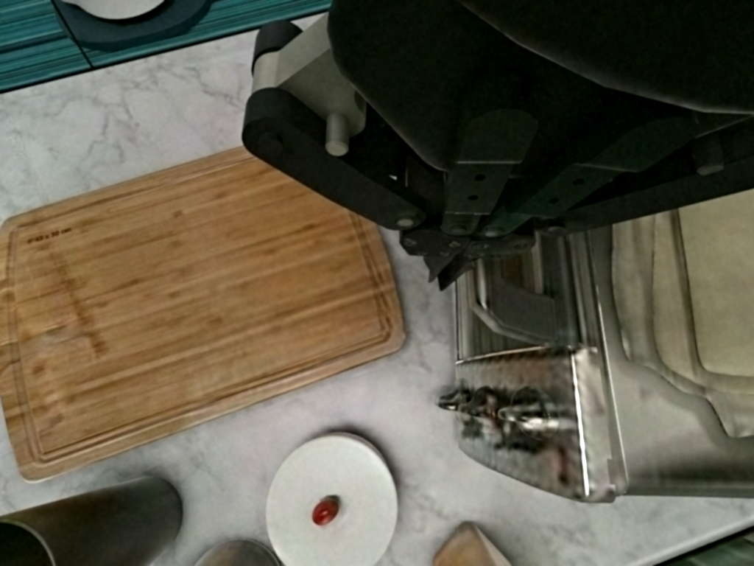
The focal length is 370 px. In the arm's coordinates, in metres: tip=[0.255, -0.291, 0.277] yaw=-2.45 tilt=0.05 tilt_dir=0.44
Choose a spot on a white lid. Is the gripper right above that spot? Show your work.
White lid: at (339, 526)
Spot straight below the gripper: (405, 328)
Error right in the image ~ -0.060 m
Error up in the image ~ -0.178 m
Image right, in the arm's axes = (cos(yaw), sin(yaw)) = (cos(-2.45), sin(-2.45)) = (-0.770, -0.638)
Image up, in the arm's axes = (-sin(yaw), cos(yaw)) = (0.638, -0.770)
Move = error right * image right + error up * image up = -0.060 * (-0.770, -0.638) + (-0.178) * (0.638, -0.770) = (-0.067, 0.175) m
New position = tip + move = (0.255, -0.291) + (-0.067, 0.175) = (0.188, -0.116) m
Distance to move = sqrt((-0.067)**2 + 0.175**2) = 0.187 m
Lined up (within 0.02 m)? 0.187 >= 0.02, so no
